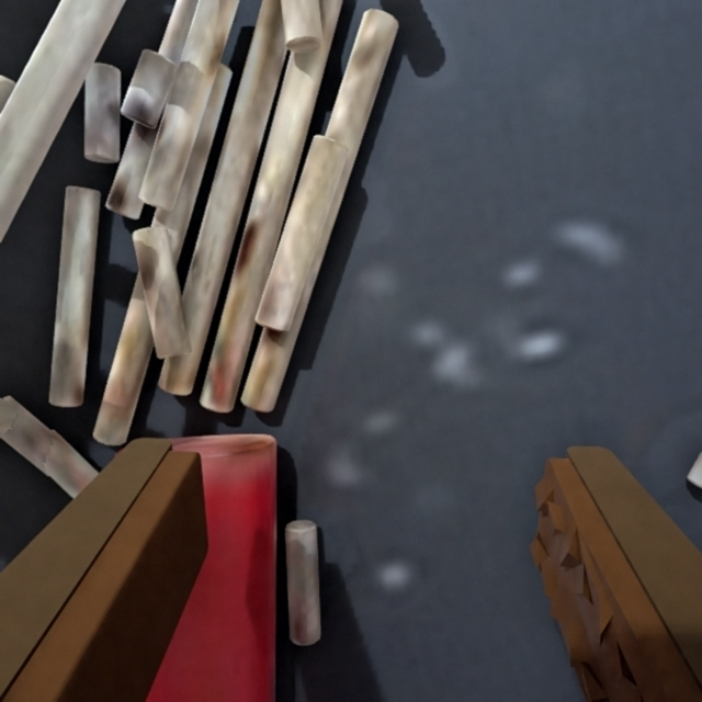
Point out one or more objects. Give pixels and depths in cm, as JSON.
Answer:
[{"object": "short wooden dowel", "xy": [306, 561], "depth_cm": 9.6}]

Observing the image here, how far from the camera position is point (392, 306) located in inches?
3.76

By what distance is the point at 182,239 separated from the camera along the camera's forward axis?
0.320ft

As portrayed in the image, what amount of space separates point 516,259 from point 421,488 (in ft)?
0.120

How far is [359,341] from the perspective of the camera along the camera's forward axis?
0.097 m

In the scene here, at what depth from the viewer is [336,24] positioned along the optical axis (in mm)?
94

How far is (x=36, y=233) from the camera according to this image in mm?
105

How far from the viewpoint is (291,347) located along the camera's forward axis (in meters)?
0.095

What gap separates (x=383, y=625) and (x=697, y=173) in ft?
0.261

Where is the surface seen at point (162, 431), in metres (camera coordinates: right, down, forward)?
(-0.030, 0.013, 0.104)

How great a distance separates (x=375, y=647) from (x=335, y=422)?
36 millimetres

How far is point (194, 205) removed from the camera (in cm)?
10.0

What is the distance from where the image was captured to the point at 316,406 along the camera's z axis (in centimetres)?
9.9

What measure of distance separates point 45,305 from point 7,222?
44mm

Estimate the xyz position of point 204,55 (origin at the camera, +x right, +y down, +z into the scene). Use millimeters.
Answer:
(-20, -40, 88)
